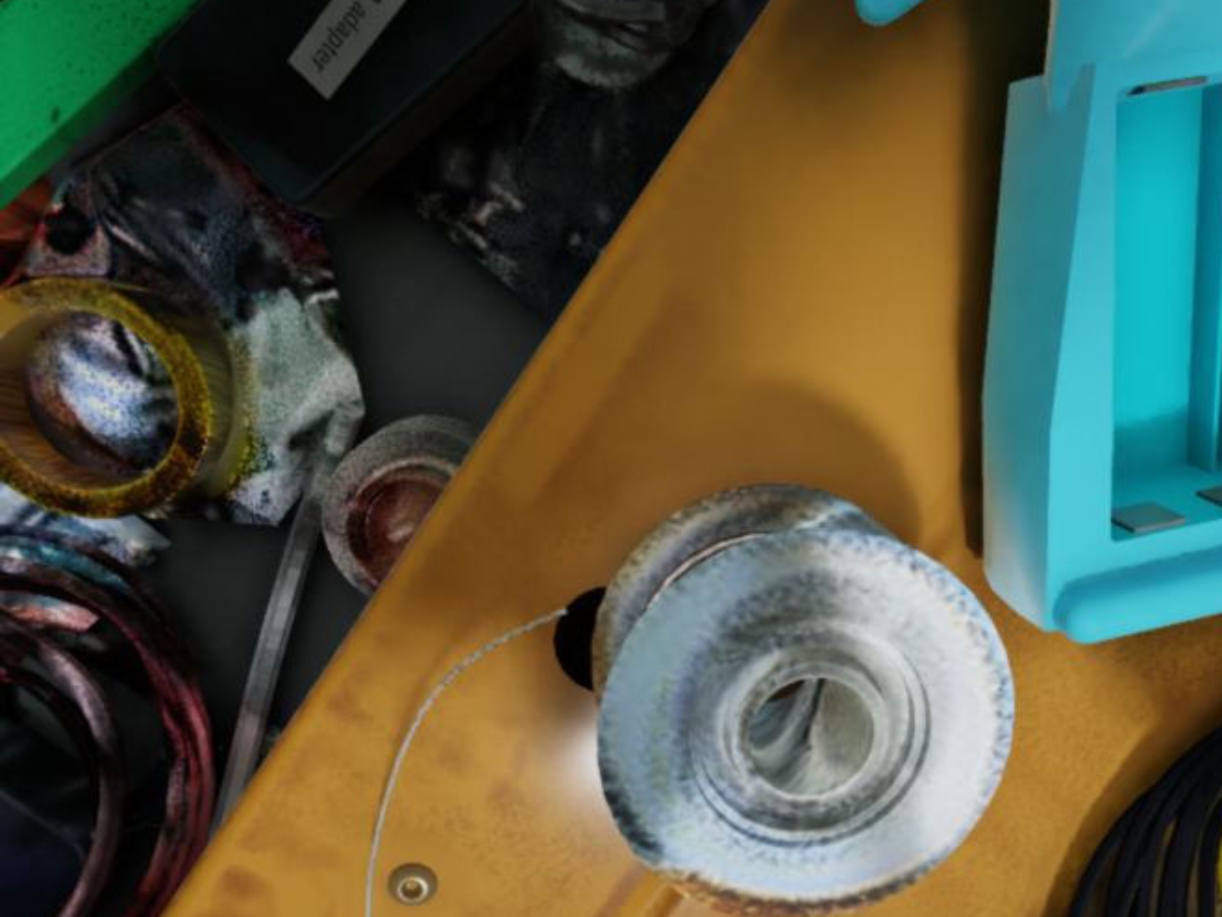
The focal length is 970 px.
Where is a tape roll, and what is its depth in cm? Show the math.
Location: (39, 465)
Endpoints: (116, 279), (116, 518)
Size in pixels = 518 - 279 = 239 px
Actual size ≈ 5.5 cm
Distance = focal length · actual size / size in pixels = 970 · 5.5 / 239 = 22.3 cm
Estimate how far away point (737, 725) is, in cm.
12.4
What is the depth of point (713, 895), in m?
0.130
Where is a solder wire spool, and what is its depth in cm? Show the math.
Location: (891, 673)
Endpoints: (607, 585), (964, 837)
Size in pixels = √((964 - 607)² + (837 - 585)²) = 437 px
Actual size ≈ 6.3 cm
Distance = focal length · actual size / size in pixels = 970 · 6.3 / 437 = 14.0 cm
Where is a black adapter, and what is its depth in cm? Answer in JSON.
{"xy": [408, 6], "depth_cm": 20.1}
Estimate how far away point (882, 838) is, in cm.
13.1
